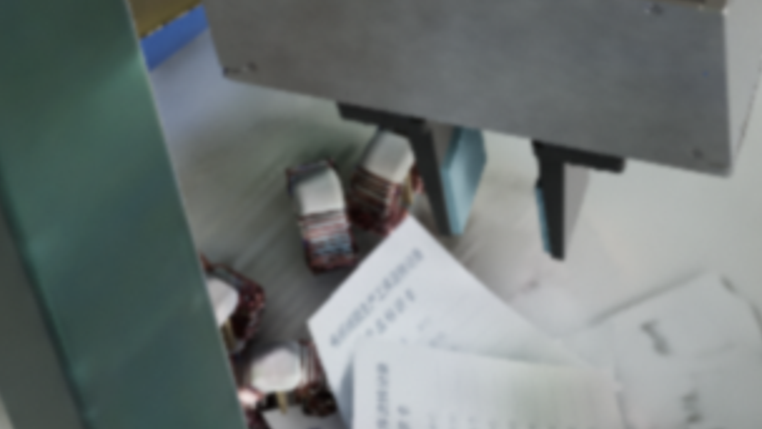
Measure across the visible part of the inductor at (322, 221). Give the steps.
Physical size ≈ 3.6 cm
Edge pixels: (308, 163), (335, 270)
Size in pixels = √((335 − 308)² + (270 − 163)²) = 110 px
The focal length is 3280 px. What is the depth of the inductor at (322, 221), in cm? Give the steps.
Depth = focal length × physical size ÷ size in pixels = 3280 × 3.6 ÷ 110 = 107.3 cm
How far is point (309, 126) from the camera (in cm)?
111.0
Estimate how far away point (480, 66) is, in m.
0.908
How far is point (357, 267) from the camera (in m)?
1.078
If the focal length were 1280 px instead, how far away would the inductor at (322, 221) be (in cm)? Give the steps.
Depth = focal length × physical size ÷ size in pixels = 1280 × 3.6 ÷ 110 = 41.9 cm
